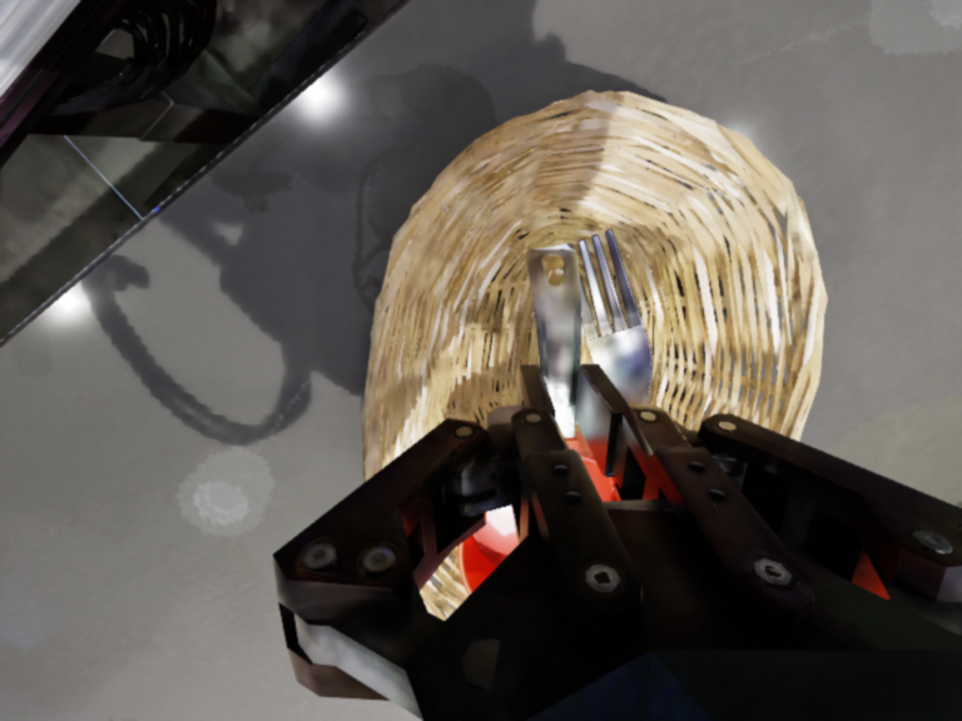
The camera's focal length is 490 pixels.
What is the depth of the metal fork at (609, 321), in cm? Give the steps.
Actual span ≈ 2.4 cm
Opposite edges: (583, 329), (639, 313)
Span in pixels = √((639 - 583)² + (329 - 313)²) = 58 px
Distance from the camera = focal length × actual span / span in pixels = 490 × 2.4 / 58 = 20.3 cm
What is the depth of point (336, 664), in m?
0.08
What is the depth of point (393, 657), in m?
0.07
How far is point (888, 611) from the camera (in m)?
0.08
